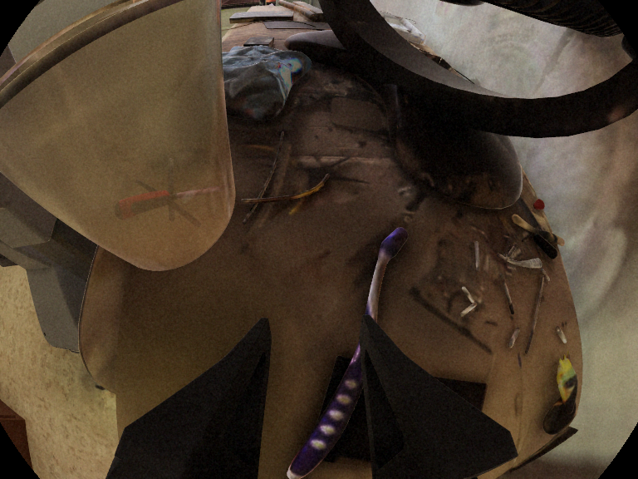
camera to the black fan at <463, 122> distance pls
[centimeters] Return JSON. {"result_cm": 20.9}
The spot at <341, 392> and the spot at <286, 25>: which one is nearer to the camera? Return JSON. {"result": "spot at <341, 392>"}
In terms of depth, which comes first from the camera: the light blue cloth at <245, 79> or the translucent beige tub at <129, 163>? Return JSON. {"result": "translucent beige tub"}
